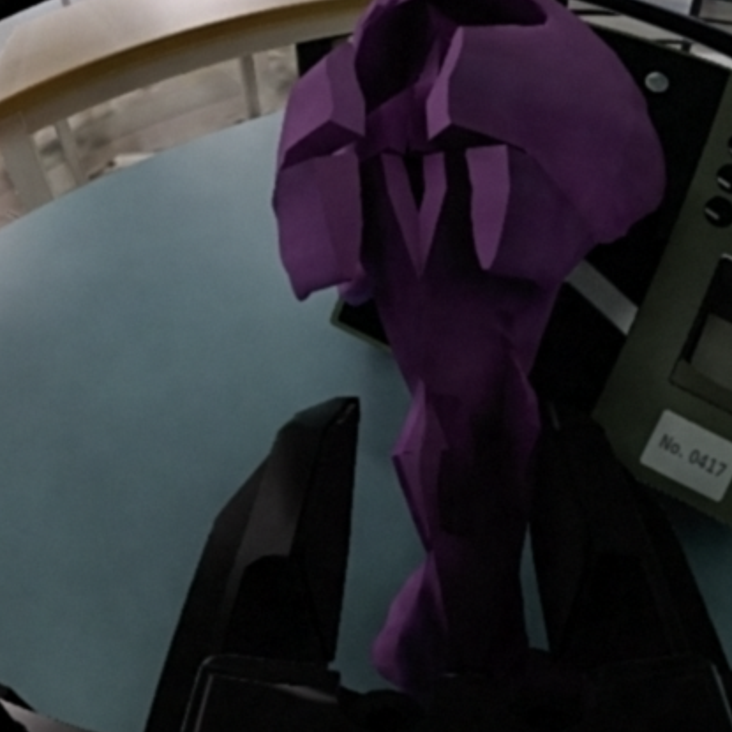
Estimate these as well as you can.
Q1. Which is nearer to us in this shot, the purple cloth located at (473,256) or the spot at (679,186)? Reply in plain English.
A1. The purple cloth located at (473,256), by the look of it.

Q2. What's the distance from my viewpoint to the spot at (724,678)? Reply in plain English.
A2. Around 3.6 cm.

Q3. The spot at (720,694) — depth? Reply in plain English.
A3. Depth: 2.4 cm.

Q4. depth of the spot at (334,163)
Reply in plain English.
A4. Approximately 7.3 cm.

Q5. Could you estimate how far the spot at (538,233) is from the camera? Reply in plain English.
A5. The camera is 6.8 cm from the spot at (538,233).

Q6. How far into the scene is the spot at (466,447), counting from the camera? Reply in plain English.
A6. Somewhere near 7.3 cm.

